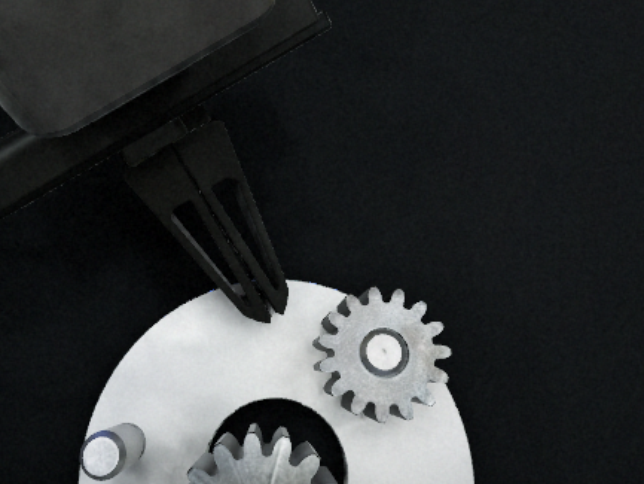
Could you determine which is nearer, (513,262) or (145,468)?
(145,468)

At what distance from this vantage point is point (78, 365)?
17.6 centimetres

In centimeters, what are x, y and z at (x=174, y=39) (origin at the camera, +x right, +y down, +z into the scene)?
(-1.9, -2.7, 6.2)

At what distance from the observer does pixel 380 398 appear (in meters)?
0.152

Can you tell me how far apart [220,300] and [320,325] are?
3.9cm

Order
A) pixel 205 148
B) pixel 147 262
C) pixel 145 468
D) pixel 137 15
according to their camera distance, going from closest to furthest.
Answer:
pixel 137 15
pixel 205 148
pixel 145 468
pixel 147 262

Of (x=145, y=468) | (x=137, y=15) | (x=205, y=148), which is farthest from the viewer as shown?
(x=145, y=468)

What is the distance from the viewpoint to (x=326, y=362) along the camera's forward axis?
0.502ft

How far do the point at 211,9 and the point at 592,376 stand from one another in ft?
0.631

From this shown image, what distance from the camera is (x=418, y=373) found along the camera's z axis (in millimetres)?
155

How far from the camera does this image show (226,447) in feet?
0.381

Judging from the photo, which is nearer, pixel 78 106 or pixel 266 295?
pixel 78 106

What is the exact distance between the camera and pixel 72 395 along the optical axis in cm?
17.3

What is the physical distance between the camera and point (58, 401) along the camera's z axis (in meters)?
0.172

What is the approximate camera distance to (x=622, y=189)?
8.47 inches

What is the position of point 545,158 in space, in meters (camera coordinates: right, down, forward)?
(0.092, -0.035, 0.216)

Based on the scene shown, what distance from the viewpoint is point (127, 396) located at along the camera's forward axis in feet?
0.550

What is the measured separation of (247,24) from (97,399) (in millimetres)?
158

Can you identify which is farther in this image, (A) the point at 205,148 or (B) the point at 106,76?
(A) the point at 205,148

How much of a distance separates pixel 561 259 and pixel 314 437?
0.393ft

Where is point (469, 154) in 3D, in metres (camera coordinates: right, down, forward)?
(0.061, -0.037, 0.213)

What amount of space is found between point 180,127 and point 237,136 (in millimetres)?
77

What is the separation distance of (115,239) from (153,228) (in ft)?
0.053
